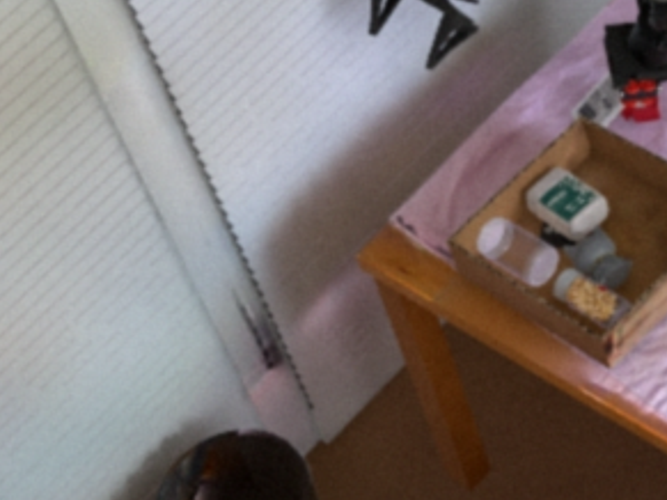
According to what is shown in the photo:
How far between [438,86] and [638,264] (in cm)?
54.3

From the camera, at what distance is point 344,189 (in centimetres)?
277.6

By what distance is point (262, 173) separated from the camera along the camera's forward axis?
103.65 inches

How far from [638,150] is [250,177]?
518 millimetres

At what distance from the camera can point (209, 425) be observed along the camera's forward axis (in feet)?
9.284

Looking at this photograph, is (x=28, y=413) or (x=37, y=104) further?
(x=28, y=413)

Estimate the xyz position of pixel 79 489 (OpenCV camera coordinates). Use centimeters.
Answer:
(-33.9, 31.9, 268.5)

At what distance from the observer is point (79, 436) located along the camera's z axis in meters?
2.638

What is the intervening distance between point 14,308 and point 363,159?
1.884ft

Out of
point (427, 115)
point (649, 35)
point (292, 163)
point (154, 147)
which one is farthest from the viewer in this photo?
point (427, 115)

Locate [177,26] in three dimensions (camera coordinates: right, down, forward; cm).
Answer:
(-18.7, -26.8, 240.0)

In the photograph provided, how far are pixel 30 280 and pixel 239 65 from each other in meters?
0.372

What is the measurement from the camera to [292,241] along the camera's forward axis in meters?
2.742

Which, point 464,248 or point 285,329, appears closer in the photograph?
point 464,248

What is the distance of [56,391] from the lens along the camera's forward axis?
2567mm

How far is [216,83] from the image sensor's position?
249.4 centimetres

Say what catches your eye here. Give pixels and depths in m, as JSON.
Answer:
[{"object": "white green swab container", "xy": [560, 212], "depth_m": 2.417}, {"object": "clear plastic jar", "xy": [539, 264], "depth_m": 2.391}]

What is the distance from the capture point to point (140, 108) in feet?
8.008
